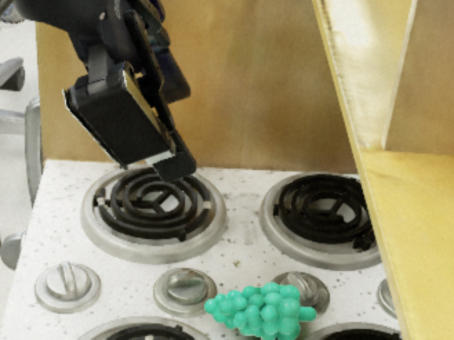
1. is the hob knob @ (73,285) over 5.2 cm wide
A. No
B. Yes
A
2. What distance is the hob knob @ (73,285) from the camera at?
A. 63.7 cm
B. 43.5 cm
A
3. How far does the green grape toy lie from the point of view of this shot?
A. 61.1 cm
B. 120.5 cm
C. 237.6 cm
A
